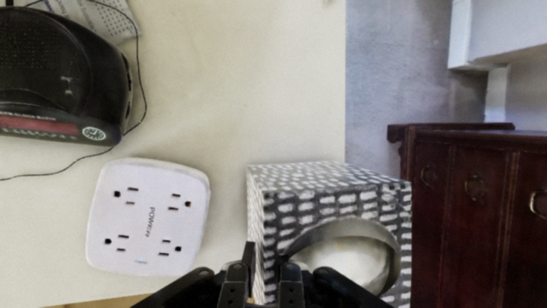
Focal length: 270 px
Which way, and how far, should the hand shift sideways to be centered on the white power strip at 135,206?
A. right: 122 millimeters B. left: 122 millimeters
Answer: B
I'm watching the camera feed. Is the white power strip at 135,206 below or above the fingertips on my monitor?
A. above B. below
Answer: A
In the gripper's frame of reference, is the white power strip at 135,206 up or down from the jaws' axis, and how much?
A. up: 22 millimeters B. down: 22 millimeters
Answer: A
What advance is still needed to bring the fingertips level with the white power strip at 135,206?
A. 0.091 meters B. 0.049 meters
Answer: B
